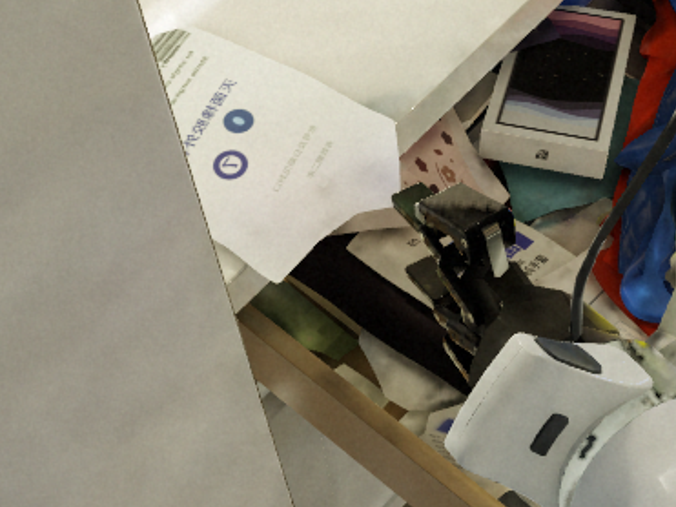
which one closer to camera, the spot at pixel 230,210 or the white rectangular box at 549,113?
The spot at pixel 230,210, it seems.
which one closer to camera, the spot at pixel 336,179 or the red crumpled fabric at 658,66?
The spot at pixel 336,179, it seems.
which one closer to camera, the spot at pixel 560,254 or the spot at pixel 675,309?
The spot at pixel 675,309, it seems.
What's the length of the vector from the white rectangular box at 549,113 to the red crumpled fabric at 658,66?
That's roughly 107 mm.
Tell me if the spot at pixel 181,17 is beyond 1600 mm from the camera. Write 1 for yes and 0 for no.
0
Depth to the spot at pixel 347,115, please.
753 mm from the camera.
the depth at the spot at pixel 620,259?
Estimated at 841 mm.
